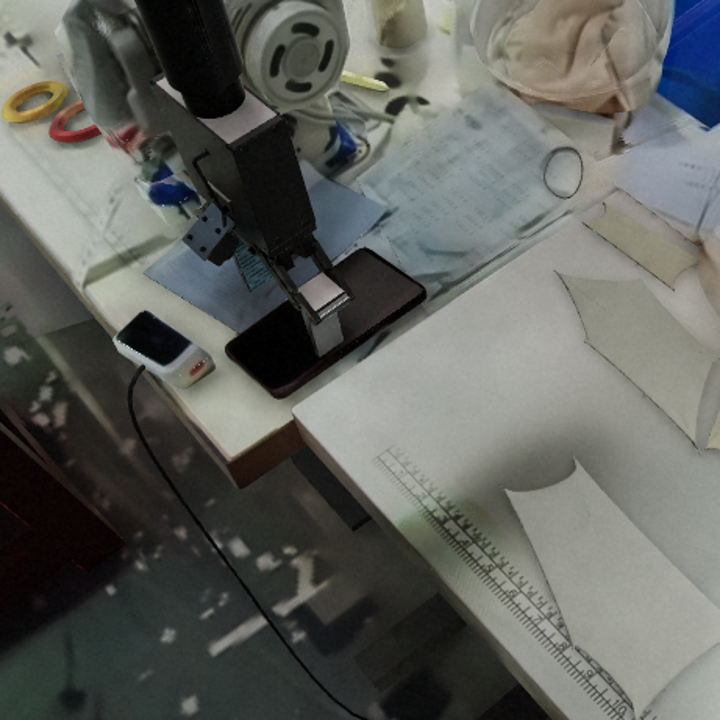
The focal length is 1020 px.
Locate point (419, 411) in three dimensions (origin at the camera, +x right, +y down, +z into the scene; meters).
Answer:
(0.046, 0.040, 0.775)

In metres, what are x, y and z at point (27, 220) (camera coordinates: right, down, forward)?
(-0.294, -0.120, 1.001)

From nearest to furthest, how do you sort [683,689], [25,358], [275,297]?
[683,689], [275,297], [25,358]

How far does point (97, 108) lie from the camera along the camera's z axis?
88.1 cm

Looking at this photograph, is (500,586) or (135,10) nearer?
(500,586)

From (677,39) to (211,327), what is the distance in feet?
1.845

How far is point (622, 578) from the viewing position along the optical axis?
0.658 meters

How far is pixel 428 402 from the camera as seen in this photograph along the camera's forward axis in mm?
779

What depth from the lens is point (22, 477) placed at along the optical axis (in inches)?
58.27

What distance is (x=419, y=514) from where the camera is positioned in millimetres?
721

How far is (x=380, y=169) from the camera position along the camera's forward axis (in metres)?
0.966

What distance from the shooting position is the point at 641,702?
1.984ft

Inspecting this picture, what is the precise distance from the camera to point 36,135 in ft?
3.522

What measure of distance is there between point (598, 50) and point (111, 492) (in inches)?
43.65

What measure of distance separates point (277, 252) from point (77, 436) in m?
1.196

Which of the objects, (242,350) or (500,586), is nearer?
(500,586)

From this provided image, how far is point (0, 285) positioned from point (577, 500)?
137.5 centimetres
